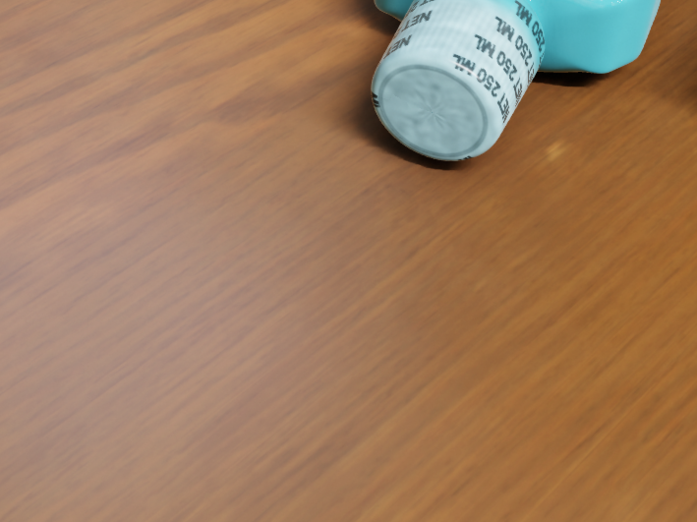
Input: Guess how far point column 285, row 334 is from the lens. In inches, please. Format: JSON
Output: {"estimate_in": 9}
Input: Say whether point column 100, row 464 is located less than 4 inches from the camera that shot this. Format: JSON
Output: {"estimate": false}
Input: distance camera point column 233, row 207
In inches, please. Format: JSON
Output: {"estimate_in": 10}
